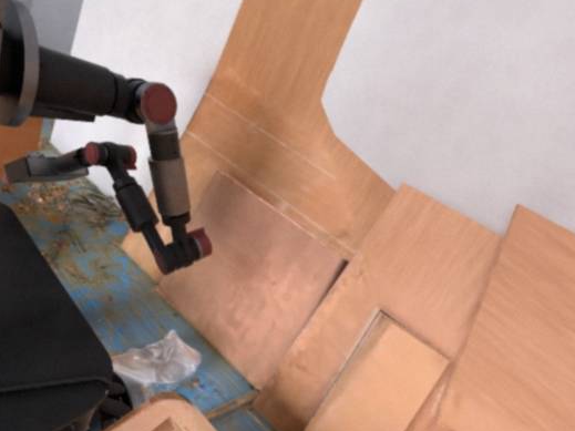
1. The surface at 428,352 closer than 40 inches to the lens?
Yes.
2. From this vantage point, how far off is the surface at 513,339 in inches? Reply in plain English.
The camera is 27.1 inches from the surface at 513,339.
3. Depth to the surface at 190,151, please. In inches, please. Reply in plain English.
45.8 inches from the camera.
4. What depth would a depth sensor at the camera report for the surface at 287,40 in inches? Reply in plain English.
Approximately 40.0 inches.
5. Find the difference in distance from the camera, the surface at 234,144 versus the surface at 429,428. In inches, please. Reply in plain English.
My estimate is 13.7 inches.
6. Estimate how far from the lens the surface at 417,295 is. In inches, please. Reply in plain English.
Looks like 30.9 inches.
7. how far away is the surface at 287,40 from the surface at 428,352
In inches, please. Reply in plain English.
roughly 38.2 inches
